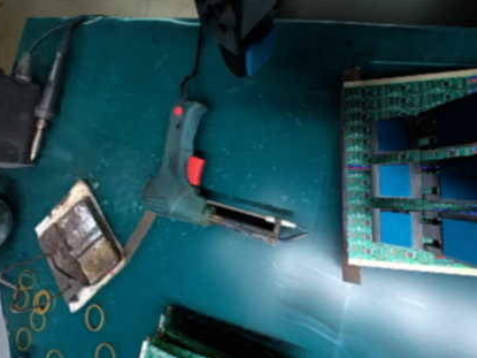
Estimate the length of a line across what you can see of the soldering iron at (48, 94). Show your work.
Real size: about 19.3 cm
Opposite edges: (36, 155), (60, 41)
Size in the image = sqrt((60 - 36)^2 + (155 - 41)^2) = 116 px
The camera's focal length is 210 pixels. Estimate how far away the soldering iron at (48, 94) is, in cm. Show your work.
Depth = focal length * real size / size in the image = 210 * 19.3 / 116 = 34.9 cm
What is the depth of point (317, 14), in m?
0.60
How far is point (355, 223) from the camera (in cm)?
18.7
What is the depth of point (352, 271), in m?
0.19
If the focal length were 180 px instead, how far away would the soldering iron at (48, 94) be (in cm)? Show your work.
Depth = focal length * real size / size in the image = 180 * 19.3 / 116 = 29.9 cm
